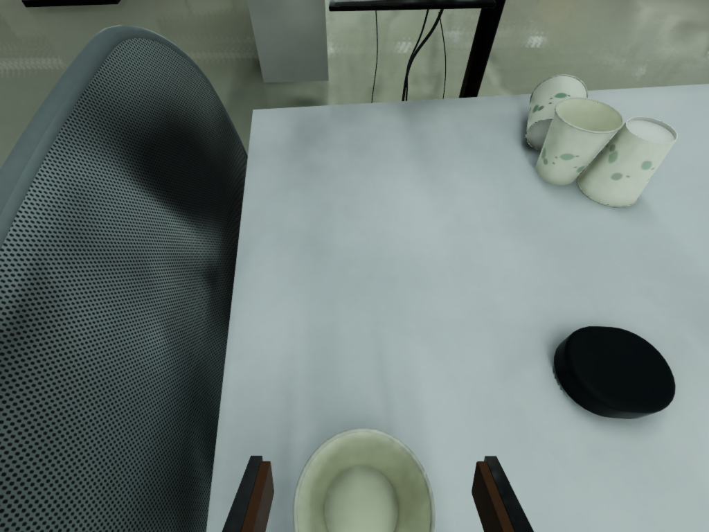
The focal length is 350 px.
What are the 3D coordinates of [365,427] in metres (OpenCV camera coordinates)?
(0.009, 0.130, 0.281)

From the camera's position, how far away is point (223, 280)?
0.410m

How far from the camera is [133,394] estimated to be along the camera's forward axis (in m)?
0.241

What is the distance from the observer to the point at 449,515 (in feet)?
0.809

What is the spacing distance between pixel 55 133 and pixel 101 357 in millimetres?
150

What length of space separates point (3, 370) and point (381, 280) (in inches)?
11.08

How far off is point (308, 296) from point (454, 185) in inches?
9.65

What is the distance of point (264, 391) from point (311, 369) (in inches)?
1.71

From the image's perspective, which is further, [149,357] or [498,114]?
[498,114]

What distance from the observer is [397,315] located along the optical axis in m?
0.340

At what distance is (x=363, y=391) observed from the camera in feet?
0.974

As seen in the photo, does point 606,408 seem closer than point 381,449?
No

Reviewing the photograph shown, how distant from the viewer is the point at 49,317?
0.649 feet

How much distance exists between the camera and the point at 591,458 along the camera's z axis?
0.879 feet

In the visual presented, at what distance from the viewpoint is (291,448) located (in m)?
0.271

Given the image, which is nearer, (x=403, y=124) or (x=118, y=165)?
(x=118, y=165)

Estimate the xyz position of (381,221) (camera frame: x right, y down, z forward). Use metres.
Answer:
(0.032, -0.053, 0.414)

